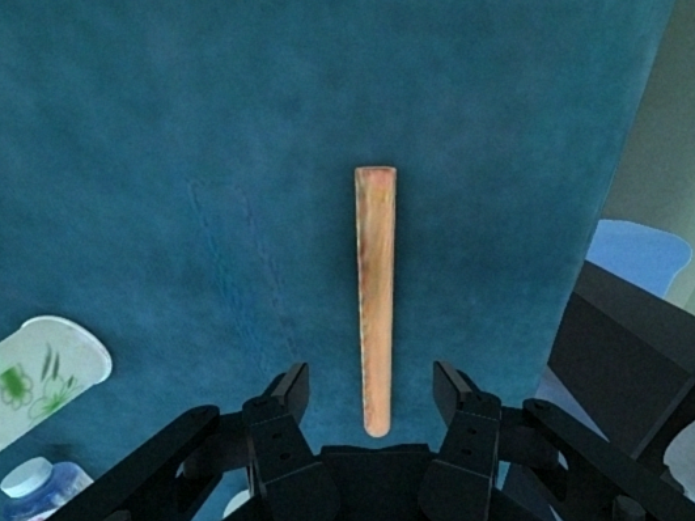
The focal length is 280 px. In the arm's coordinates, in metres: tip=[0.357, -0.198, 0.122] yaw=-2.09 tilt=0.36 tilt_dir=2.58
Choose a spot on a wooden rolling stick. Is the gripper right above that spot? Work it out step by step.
Wooden rolling stick: at (376, 284)
Where the gripper would land: (371, 311)
Error right in the picture: about 0.004 m
Error up in the picture: about 0.022 m
Picture right, in the arm's axes = (cos(yaw), sin(yaw)) = (cos(-2.09), sin(-2.09)) = (-0.496, -0.868)
Picture up, in the arm's axes = (-sin(yaw), cos(yaw)) = (0.868, -0.496)
Move = error right * picture right + error up * picture up = 0.004 * (-0.496, -0.868) + 0.022 * (0.868, -0.496) = (0.017, -0.014) m
Target = tip + move = (0.357, -0.198) + (0.017, -0.014) = (0.374, -0.212) m
Length of the move = sqrt(0.017^2 + (-0.014)^2) = 0.022 m
Lined up (within 0.02 m)? 0.022 >= 0.02, so no
